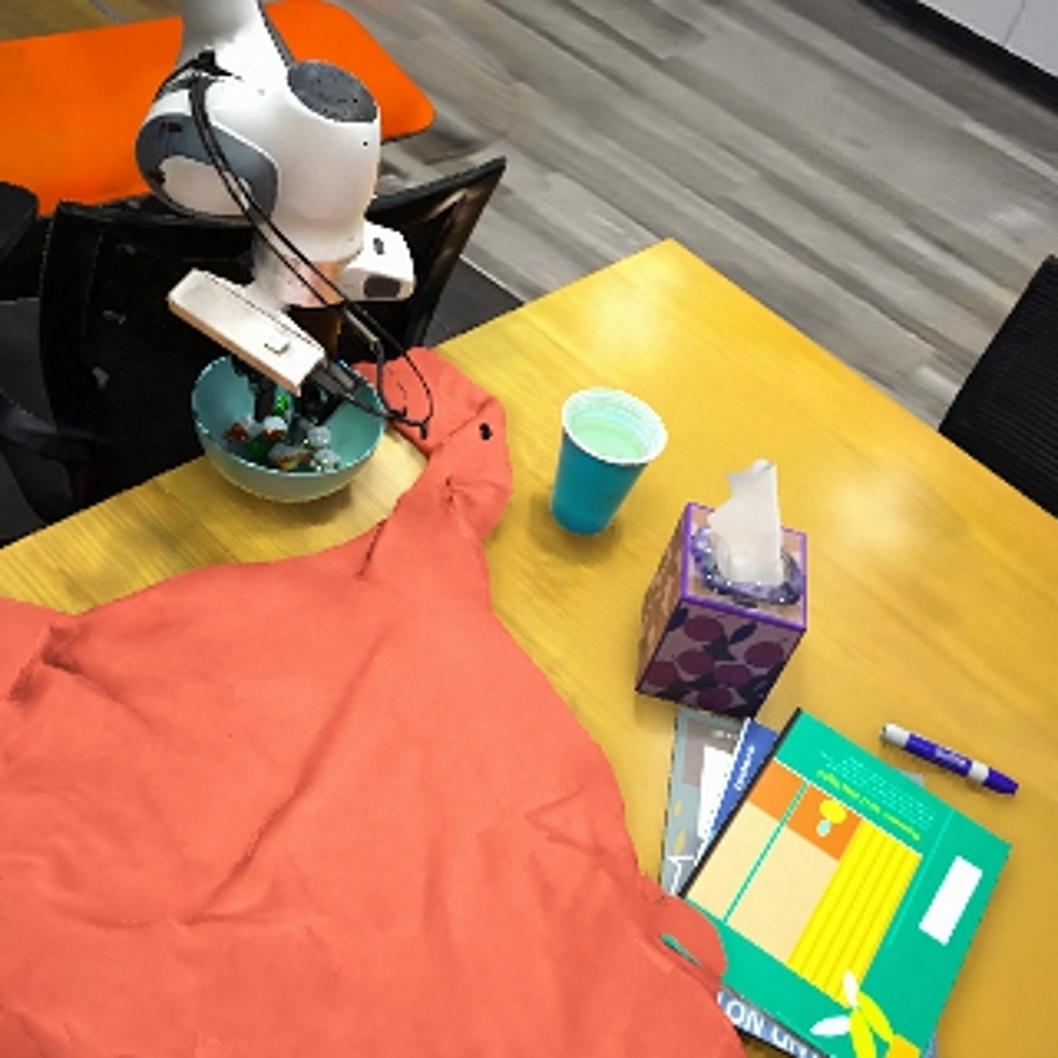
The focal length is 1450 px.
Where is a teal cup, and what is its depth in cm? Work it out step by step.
Position in the image: (606, 464)
Endpoints: (598, 534), (618, 390)
Size in the image = √((618 - 598)² + (534 - 390)²) = 145 px
True size ≈ 13.6 cm
Distance from the camera = focal length · true size / size in the image = 1450 · 13.6 / 145 = 136.0 cm
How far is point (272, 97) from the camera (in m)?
1.052
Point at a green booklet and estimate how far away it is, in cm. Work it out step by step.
Position in the image: (871, 851)
Endpoints: (720, 825), (955, 976)
Size in the image = √((955 - 720)² + (976 - 825)²) = 279 px
True size ≈ 20.7 cm
Distance from the camera = focal length · true size / size in the image = 1450 · 20.7 / 279 = 107.6 cm
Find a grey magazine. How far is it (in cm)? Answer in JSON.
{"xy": [686, 808], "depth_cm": 117.0}
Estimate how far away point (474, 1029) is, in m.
0.973
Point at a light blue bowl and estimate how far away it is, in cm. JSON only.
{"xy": [226, 388], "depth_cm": 134.0}
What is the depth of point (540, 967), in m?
1.043
